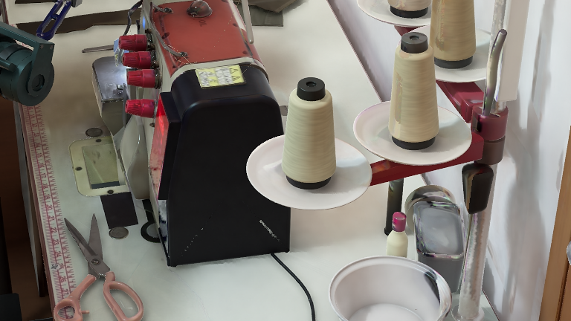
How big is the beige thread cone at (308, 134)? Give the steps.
Real span ≈ 11.9 cm
Edge pixels: (308, 77), (308, 189)
Span in pixels = 189 - 77 = 112 px
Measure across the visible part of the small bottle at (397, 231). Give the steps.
Real span ≈ 5.7 cm
Edge pixels: (396, 256), (399, 211)
Span in pixels = √((399 - 396)² + (256 - 211)²) = 45 px
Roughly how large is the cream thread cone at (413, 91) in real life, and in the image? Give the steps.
Real span ≈ 12.8 cm
Edge pixels: (413, 32), (413, 149)
Span in pixels = 149 - 32 = 117 px
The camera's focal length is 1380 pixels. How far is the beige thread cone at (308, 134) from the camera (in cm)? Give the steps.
Depth = focal length × real span / span in pixels = 1380 × 11.9 / 112 = 146.6 cm
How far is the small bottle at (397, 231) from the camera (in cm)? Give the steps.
Depth = focal length × real span / span in pixels = 1380 × 5.7 / 45 = 174.8 cm
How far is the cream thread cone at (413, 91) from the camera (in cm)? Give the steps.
Depth = focal length × real span / span in pixels = 1380 × 12.8 / 117 = 151.0 cm
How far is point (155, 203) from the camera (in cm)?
180.3
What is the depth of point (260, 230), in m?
1.742
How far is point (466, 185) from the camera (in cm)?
153.1
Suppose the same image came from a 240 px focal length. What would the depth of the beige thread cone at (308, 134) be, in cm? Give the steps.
Depth = focal length × real span / span in pixels = 240 × 11.9 / 112 = 25.5 cm
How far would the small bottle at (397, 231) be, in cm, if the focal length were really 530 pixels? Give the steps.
Depth = focal length × real span / span in pixels = 530 × 5.7 / 45 = 67.1 cm
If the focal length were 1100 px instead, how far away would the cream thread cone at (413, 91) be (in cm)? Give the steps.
Depth = focal length × real span / span in pixels = 1100 × 12.8 / 117 = 120.3 cm
